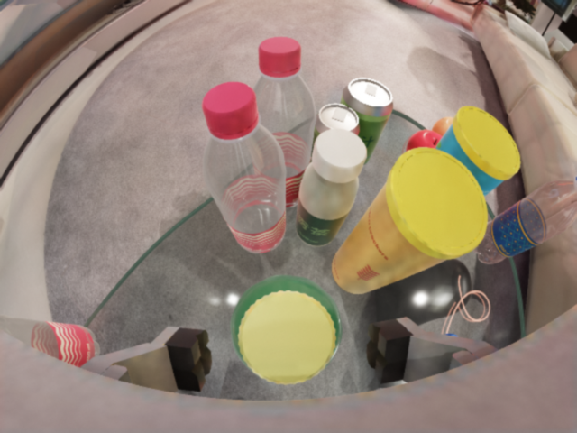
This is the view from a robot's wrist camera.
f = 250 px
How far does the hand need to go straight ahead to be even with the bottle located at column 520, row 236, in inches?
~4.9 in
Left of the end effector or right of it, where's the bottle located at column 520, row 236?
right
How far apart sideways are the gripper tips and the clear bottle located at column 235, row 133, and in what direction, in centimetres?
left by 2.8 cm
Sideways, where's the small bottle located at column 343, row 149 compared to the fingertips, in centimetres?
right by 4.2 cm
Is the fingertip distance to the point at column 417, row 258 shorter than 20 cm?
yes
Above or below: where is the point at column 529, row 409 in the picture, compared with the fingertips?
below
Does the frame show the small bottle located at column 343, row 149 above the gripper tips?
yes
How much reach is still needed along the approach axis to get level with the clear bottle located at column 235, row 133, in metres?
~0.048 m
